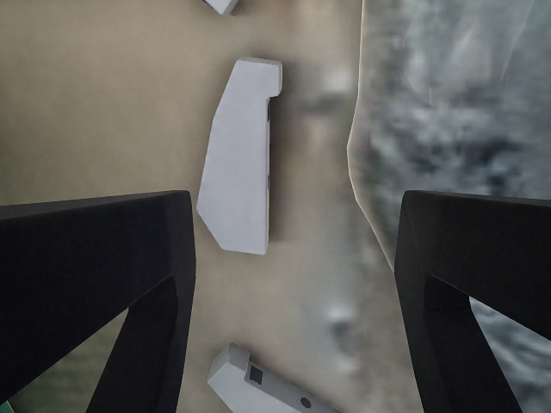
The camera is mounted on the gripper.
Shift needed to aim at the surface at (171,33), excluding any forward motion? (Unit: centimeters) Number only. Count right and down as positive.
Answer: -2.5, -2.4
Along the direction of approach, how far does the surface at (275,359) lie ahead of the tips? (Unit: centimeters) Number only.
Answer: 3.5
to reach the surface at (237,169) do the jaws go right? Write 1 for yes and 0 for no.
Answer: 0
Determine if the end effector, advanced 7 centimetres along its pointing direction, would still be short of the surface at (237,169). Write 1 for yes and 0 for no.
Answer: 0
Distance of the surface at (171,33) from the lens? (Unit: centimeters) Number only.
Answer: 10.3
Could you tell me how far to the left or right the surface at (275,359) is from the fingers? (Unit: centimeters) Number only. Positive means right.
Answer: -0.3
In the picture from the camera on the wrist, what's the up/down difference between the surface at (275,359) and the gripper's direction line? (Unit: centimeters) Number only. Count down as positive.
Answer: 5.7
